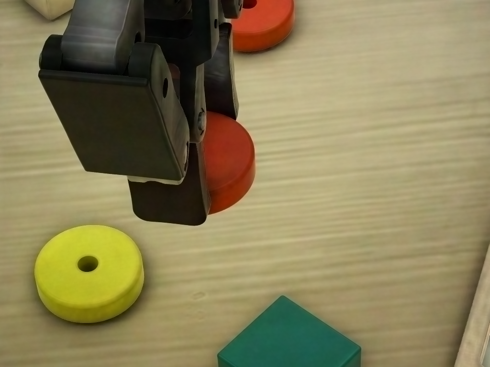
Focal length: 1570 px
the yellow disc at [110, 264] span across: 3.7 centimeters
